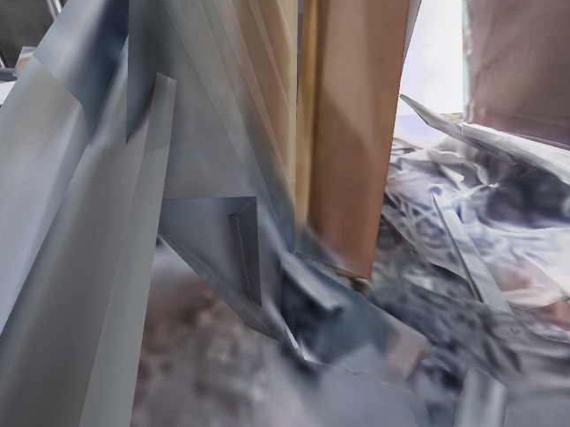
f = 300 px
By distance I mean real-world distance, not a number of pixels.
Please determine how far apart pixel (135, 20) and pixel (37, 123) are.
35 mm
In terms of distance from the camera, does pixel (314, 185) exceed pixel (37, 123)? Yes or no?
Yes.
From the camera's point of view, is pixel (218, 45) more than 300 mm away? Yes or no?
No.
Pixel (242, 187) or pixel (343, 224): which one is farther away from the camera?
Pixel (343, 224).
